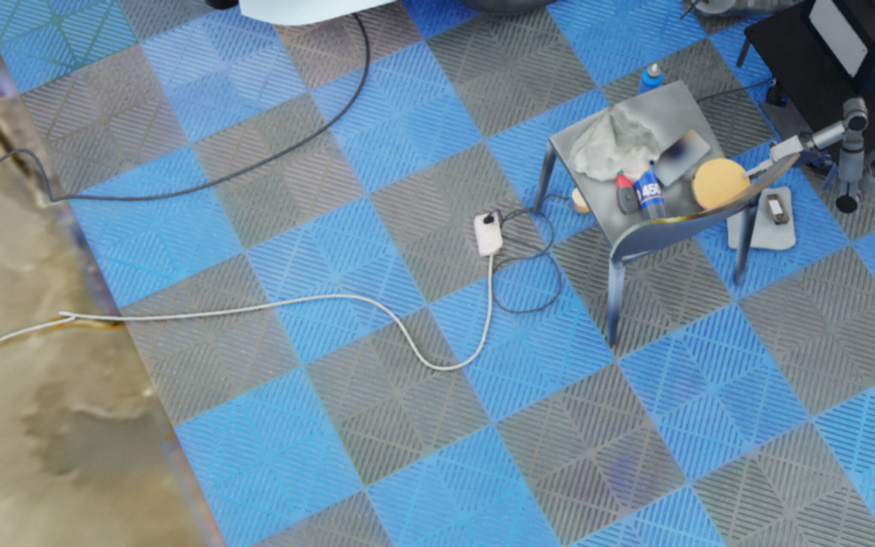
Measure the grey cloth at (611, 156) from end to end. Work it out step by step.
Physical size ≈ 20.1 cm
Opposite edges: (593, 178), (641, 123)
Apparent size = √((641 − 593)² + (178 − 123)²) = 73 px
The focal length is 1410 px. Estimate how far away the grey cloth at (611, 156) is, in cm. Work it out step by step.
Depth = focal length × physical size / apparent size = 1410 × 20.1 / 73 = 388.2 cm
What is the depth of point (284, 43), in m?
4.403
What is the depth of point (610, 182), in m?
3.731
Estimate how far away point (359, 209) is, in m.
4.184
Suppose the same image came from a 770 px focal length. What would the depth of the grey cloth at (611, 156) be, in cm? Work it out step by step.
Depth = focal length × physical size / apparent size = 770 × 20.1 / 73 = 212.0 cm
